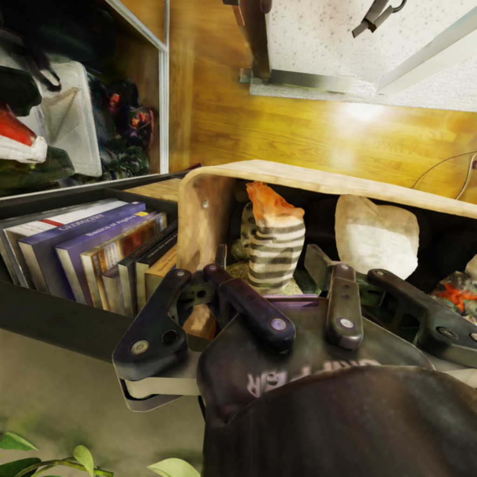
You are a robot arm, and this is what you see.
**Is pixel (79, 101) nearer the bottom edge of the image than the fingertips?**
No.

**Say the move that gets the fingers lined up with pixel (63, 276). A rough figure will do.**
31cm to the left and 11cm down should do it.

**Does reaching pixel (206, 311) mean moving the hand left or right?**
Left, judging by the image.

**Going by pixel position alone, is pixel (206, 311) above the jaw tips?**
No.

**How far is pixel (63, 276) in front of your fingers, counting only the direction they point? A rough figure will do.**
Approximately 13cm.

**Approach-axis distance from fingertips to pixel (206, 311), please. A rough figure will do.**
Still 8cm.

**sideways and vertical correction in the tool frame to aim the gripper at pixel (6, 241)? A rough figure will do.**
To line the gripper up with pixel (6, 241) in its own frame, it should move 40cm to the left and 5cm down.

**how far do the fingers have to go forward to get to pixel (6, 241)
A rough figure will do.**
15cm along the approach axis.

